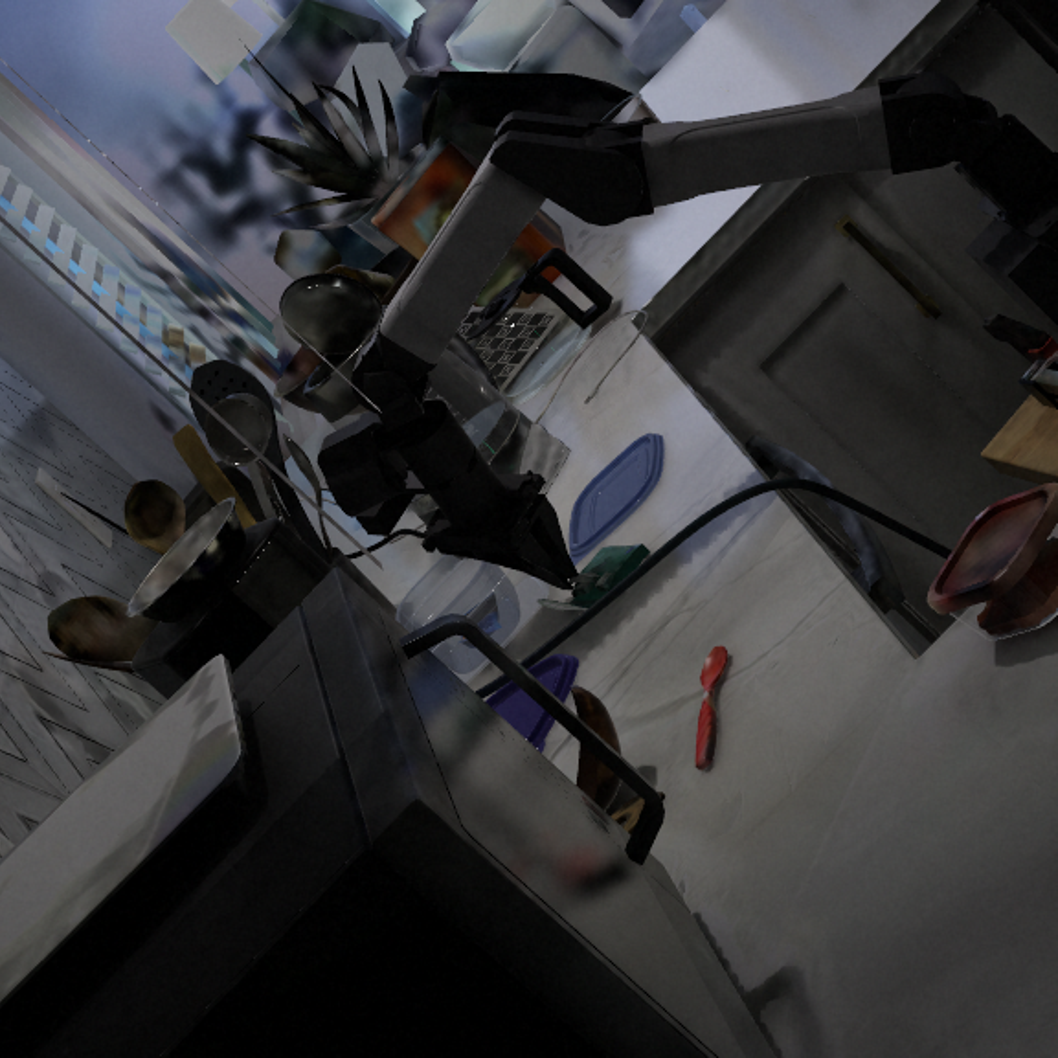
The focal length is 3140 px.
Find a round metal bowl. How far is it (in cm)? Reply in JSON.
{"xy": [204, 540], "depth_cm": 278.2}
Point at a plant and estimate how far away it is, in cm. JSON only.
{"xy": [370, 177], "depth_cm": 417.0}
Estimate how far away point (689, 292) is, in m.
3.35
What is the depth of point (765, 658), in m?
2.29
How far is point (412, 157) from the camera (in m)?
4.23
